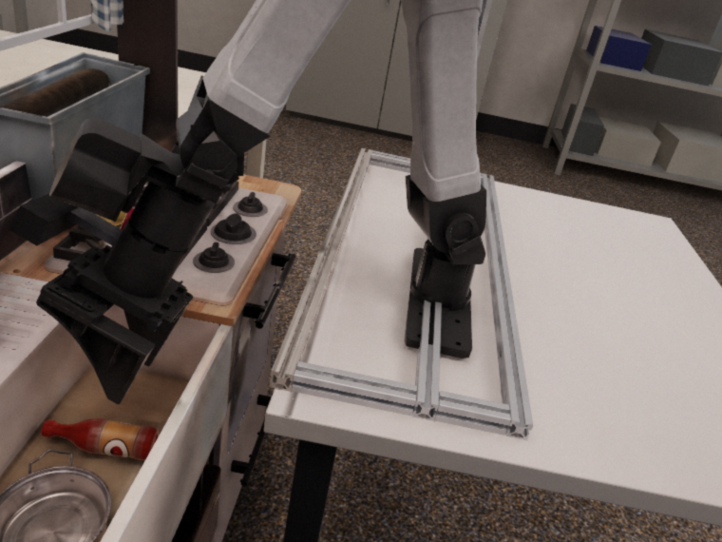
Measured point to point, the silver metal container at (34,523) and the surface at (332,454) are 26.8cm apart.
The camera sees the silver metal container at (34,523) at a depth of 55.1cm.
The range from the camera to the red bottle at (102,430) is 60.4cm.
Looking at the surface at (205,440) and the stove knob at (228,231), what sits nearer the lens is the surface at (205,440).
The z-distance from the camera to the surface at (255,140) is 49.8cm.
